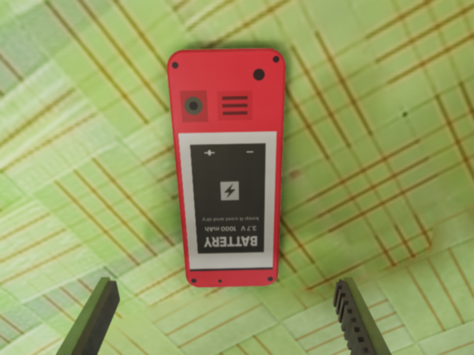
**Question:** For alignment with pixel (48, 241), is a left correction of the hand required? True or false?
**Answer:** True.

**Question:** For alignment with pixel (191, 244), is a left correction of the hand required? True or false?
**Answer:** True.

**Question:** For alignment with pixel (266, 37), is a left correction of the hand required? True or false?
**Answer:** False.

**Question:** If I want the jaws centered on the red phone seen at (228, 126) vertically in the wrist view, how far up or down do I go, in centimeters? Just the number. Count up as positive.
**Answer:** +6.5

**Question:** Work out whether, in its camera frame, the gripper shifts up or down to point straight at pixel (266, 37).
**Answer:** up

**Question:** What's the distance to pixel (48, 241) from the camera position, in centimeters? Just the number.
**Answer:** 16.8

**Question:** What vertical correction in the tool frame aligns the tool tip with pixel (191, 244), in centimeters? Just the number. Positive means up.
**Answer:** +0.8

